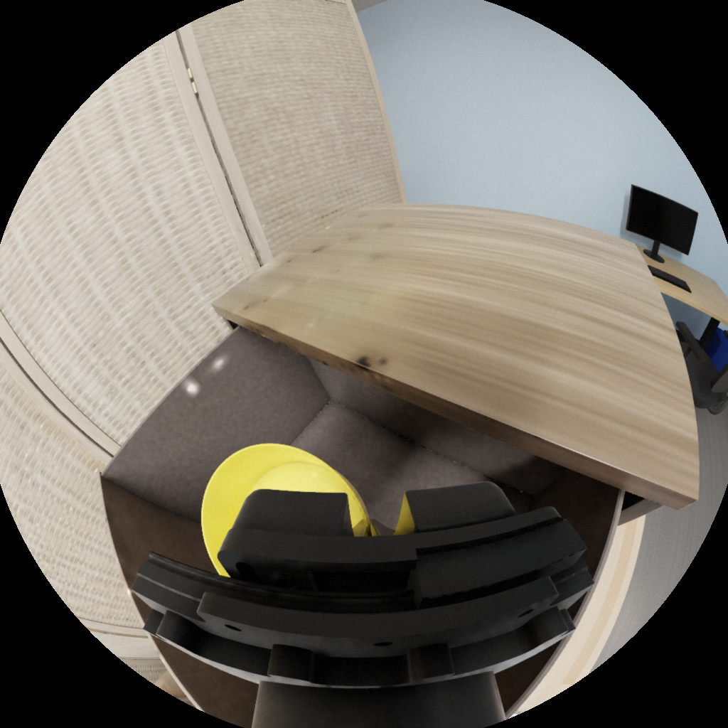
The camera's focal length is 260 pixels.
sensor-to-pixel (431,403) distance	119 mm
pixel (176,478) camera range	225 mm
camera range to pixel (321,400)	392 mm
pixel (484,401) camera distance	104 mm
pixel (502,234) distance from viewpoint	214 mm
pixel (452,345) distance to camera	130 mm
